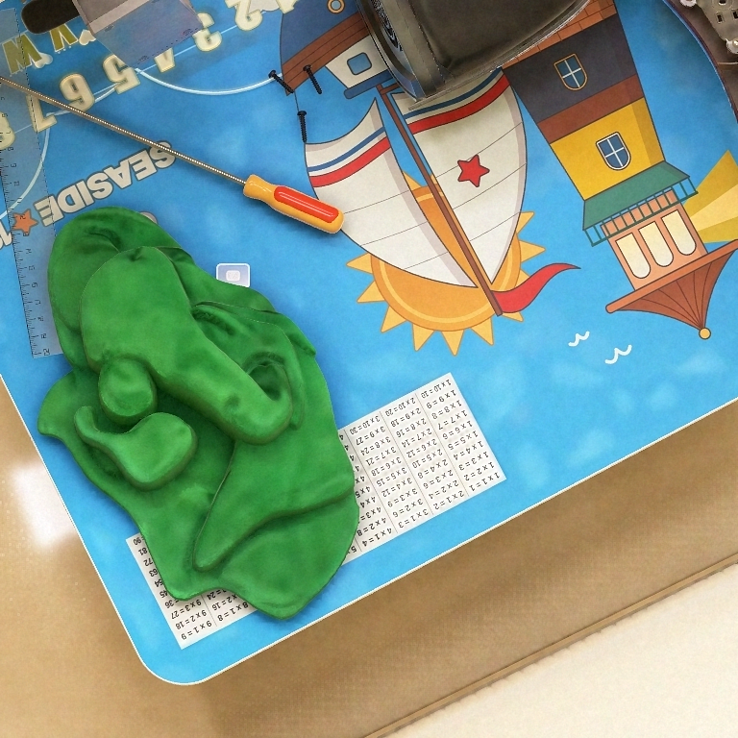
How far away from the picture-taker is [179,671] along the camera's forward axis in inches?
50.95

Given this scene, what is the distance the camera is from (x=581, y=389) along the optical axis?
132.5 cm

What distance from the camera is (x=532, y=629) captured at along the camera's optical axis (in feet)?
5.147

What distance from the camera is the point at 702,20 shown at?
132.7cm

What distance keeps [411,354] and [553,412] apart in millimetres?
87

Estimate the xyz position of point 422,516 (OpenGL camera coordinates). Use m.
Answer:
(0.030, -0.083, -1.311)

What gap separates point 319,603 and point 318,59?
12.40 inches

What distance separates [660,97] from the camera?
135.2 cm

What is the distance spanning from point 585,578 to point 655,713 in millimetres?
978

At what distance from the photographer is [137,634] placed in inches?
51.03

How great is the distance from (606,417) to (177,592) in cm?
26.3

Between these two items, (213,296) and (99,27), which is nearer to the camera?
(99,27)

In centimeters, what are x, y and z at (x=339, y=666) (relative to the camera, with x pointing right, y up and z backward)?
(-2.0, -20.0, -156.1)

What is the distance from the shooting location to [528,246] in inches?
52.60

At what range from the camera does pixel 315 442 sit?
1295 millimetres

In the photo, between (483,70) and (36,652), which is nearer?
(483,70)
